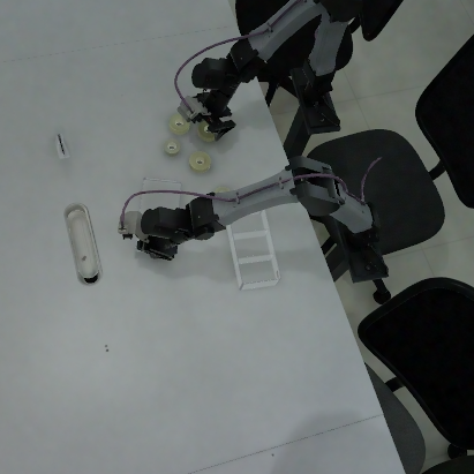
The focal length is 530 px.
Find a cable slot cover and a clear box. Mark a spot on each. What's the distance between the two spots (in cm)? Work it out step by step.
Cable slot cover: pixel (80, 224), depth ≈ 139.5 cm
Clear box: pixel (249, 257), depth ≈ 132.9 cm
Offset in the image plane ≈ 45.1 cm
Depth offset = 139.5 − 132.9 = 6.6 cm
Total distance = √(offset in the image plane² + depth offset²) = √(45.1² + 6.6²) = 45.6 cm
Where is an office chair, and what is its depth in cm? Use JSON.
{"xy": [461, 388], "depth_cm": 138.6}
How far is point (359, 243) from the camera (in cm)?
137.7
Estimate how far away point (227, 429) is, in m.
1.24
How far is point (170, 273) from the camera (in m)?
1.35
